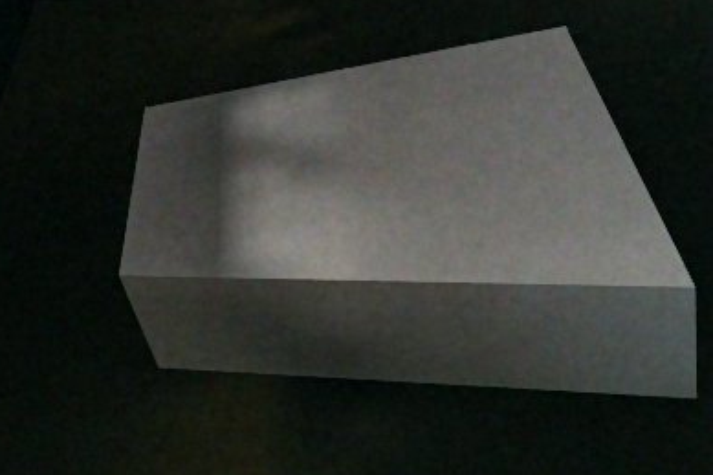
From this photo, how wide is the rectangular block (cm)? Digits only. 12.1
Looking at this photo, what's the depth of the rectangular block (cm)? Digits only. 24.4
